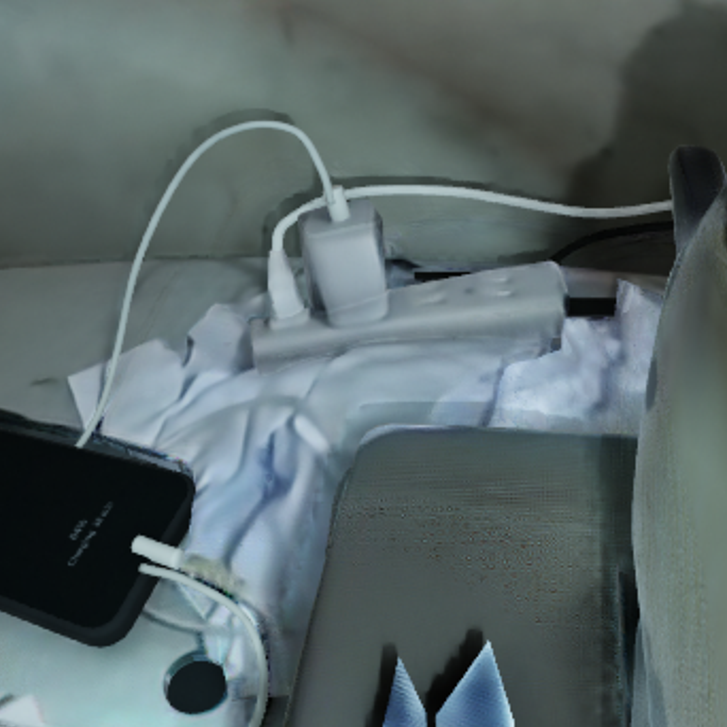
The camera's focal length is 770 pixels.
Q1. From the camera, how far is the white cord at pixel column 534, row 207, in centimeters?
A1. ~34.2 cm

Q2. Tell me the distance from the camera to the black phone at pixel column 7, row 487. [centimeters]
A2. ~31.0 cm

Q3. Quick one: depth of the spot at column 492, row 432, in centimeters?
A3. ~19.2 cm

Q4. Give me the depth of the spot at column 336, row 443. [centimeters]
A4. ~26.5 cm

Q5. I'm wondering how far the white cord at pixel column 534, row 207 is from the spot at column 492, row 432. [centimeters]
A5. ~18.0 cm

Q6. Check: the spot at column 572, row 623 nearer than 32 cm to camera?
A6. Yes

